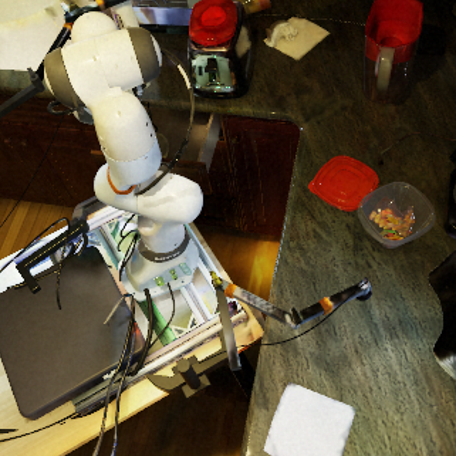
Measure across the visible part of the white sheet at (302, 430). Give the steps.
Real size ~ 16.1 cm
Opposite edges: (273, 419), (344, 446)
Size in the image = sqrt((344 - 273)**2 + (446 - 419)**2) = 76 px
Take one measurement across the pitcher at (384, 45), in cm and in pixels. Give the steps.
Real size ~ 13.8 cm
Opposite edges: (363, 41), (416, 52)
Size in the image = sqrt((416 - 363)**2 + (52 - 41)**2) = 54 px
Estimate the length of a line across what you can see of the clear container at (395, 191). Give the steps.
Real size ~ 17.6 cm
Opposite edges: (365, 229), (427, 198)
Size in the image = sqrt((427 - 365)**2 + (229 - 198)**2) = 69 px
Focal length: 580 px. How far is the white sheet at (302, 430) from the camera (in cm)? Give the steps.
Distance = focal length * real size / size in the image = 580 * 16.1 / 76 = 122.9 cm
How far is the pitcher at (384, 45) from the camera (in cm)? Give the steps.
Distance = focal length * real size / size in the image = 580 * 13.8 / 54 = 148.2 cm
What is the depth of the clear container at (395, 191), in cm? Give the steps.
Distance = focal length * real size / size in the image = 580 * 17.6 / 69 = 147.9 cm
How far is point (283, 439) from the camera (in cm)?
125.6
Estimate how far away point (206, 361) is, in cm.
144.5
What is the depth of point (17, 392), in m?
1.443
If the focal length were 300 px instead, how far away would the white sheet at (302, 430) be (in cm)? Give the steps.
Distance = focal length * real size / size in the image = 300 * 16.1 / 76 = 63.6 cm
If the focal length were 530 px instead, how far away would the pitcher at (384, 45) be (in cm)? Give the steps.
Distance = focal length * real size / size in the image = 530 * 13.8 / 54 = 135.4 cm
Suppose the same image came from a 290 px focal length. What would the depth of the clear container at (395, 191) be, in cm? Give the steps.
Distance = focal length * real size / size in the image = 290 * 17.6 / 69 = 74.0 cm
